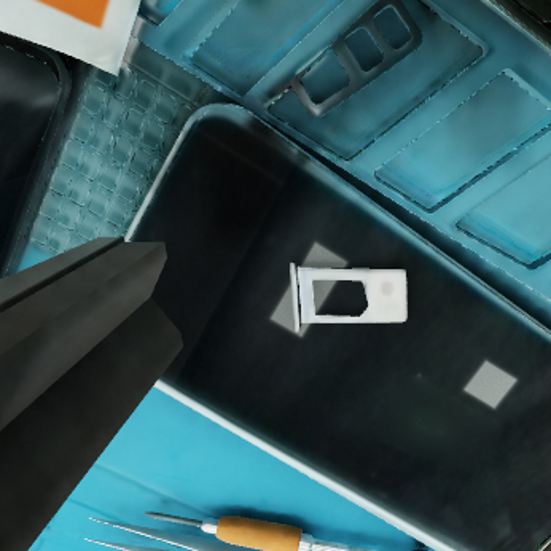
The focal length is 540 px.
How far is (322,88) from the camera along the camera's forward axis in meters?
0.147

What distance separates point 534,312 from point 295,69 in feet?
0.312

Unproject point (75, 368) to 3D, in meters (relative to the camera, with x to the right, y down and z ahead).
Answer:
(-0.027, 0.014, 0.082)

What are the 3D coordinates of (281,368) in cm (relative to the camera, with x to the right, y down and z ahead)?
(0.3, 2.8, 15.8)

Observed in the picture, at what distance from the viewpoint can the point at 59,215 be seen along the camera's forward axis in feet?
0.553

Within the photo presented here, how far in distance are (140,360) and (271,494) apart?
110 millimetres

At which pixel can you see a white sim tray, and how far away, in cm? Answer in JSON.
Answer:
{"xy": [390, 279], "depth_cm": 14.3}

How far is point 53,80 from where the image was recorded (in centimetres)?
15.0

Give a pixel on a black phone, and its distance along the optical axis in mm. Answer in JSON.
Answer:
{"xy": [433, 461], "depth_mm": 156}

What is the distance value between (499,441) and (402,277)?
61 millimetres

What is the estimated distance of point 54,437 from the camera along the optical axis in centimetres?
7.2

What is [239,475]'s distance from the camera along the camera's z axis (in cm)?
18.3

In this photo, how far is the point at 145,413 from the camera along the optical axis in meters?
0.182

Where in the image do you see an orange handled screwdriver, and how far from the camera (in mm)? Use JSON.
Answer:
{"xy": [292, 535], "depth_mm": 176}

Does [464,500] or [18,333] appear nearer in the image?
[18,333]

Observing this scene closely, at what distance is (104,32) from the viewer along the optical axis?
0.444 feet

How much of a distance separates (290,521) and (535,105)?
6.09 inches

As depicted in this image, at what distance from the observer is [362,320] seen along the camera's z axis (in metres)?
0.148
